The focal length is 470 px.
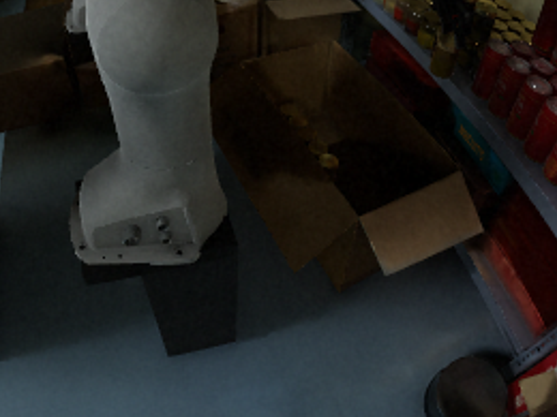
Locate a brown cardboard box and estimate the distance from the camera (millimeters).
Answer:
[425, 217], 868 millimeters

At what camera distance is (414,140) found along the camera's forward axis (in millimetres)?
1020

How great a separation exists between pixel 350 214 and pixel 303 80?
20.88 inches

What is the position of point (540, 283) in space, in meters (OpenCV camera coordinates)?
(0.520, 0.155, 0.828)

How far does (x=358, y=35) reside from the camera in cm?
150.7

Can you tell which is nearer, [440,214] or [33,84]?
[440,214]

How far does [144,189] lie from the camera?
528mm

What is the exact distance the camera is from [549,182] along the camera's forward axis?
752 mm

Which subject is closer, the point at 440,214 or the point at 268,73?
the point at 440,214

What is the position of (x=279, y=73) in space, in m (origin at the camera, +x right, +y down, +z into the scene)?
(0.008, -0.346, 1.180)

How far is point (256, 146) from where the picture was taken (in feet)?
3.205

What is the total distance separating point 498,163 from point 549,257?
0.723 ft

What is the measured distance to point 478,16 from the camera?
842 mm

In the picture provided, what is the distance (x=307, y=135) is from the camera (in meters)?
1.196

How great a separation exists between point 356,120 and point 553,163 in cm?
58.1

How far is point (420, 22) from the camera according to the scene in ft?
3.150

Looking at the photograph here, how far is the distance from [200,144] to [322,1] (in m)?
0.821
